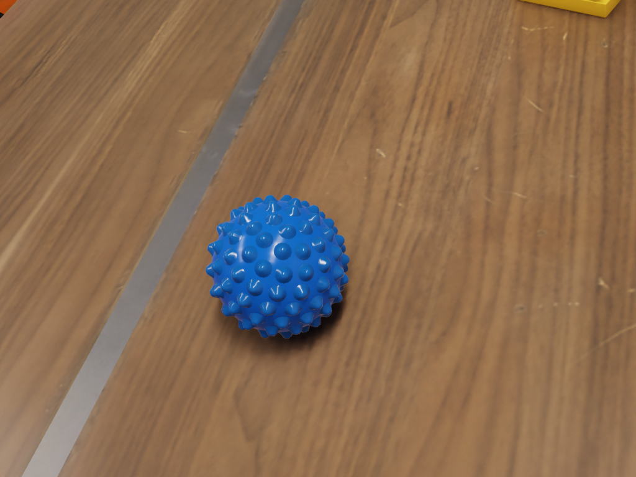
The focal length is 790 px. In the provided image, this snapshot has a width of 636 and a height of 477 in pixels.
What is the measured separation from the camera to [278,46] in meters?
0.535

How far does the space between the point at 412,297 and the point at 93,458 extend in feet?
0.527

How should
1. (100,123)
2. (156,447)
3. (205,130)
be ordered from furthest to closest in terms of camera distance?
(100,123)
(205,130)
(156,447)

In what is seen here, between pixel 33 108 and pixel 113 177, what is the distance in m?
0.119

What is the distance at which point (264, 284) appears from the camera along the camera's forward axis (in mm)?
328

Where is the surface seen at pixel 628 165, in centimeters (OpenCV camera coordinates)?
(15.4, -3.6, 39.1)

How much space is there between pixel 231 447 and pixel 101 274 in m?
0.139

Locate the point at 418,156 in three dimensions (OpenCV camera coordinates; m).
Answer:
(0.055, -0.044, 0.430)

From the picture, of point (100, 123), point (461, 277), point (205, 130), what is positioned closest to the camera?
point (461, 277)

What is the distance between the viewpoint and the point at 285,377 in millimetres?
355

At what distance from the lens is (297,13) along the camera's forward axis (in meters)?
0.558

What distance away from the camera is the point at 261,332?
0.351 metres

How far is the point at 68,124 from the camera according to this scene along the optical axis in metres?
0.532

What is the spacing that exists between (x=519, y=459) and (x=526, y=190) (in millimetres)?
145

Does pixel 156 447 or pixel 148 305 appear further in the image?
pixel 148 305

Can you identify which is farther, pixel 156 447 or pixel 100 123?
pixel 100 123

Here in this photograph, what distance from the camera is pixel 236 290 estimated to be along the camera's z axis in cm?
33.4

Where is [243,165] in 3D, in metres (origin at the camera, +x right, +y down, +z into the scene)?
(-0.043, -0.043, 0.460)

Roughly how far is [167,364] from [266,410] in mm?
60

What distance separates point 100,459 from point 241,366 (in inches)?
2.90

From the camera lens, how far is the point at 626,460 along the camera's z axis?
0.294 metres

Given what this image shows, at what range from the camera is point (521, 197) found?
0.393 metres

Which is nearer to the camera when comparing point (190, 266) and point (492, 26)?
point (190, 266)
